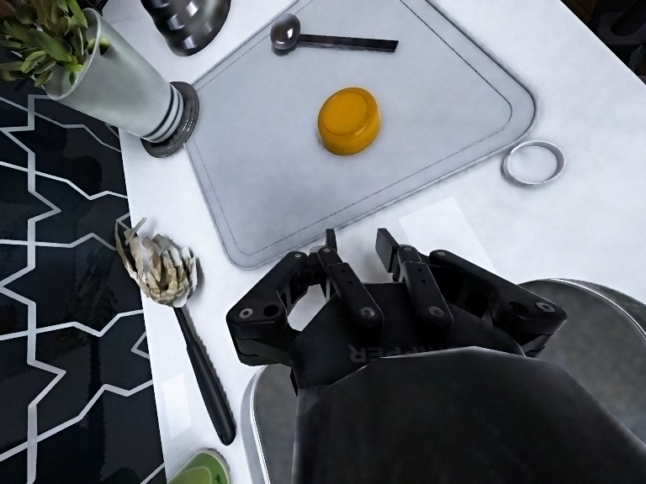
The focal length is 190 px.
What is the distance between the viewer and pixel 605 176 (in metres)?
0.17

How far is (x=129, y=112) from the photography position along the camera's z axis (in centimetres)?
26.8

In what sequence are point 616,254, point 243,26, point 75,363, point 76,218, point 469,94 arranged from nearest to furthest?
point 616,254, point 469,94, point 75,363, point 76,218, point 243,26

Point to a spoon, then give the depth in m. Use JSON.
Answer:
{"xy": [283, 28], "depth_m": 0.264}

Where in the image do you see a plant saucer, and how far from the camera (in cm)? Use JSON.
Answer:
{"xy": [193, 111], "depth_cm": 31.9}

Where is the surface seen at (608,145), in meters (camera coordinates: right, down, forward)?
(0.255, -0.086, 0.169)

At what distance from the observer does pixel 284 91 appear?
278 mm

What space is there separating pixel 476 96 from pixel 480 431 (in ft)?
0.95

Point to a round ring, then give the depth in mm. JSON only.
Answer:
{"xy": [544, 159], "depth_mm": 179}

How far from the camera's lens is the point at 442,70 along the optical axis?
0.708 ft

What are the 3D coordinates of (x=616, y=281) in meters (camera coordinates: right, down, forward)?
(0.243, 0.033, 0.157)

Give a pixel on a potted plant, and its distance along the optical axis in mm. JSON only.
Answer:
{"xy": [67, 55], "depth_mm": 211}

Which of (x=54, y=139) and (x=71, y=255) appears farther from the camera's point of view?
(x=54, y=139)

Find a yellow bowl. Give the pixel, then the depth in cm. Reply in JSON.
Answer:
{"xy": [357, 108], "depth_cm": 21.5}

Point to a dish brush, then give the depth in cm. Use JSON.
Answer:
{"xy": [164, 281], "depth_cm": 26.3}

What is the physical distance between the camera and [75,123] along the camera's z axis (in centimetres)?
32.8

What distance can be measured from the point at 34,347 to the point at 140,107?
1.052ft

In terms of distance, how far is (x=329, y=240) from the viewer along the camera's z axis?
140mm

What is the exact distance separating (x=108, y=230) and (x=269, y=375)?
35.0cm

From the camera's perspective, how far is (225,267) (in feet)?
0.89

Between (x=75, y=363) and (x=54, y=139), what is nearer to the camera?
(x=75, y=363)

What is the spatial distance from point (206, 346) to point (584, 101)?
19.76 inches

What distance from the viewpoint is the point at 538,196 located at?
0.587 feet
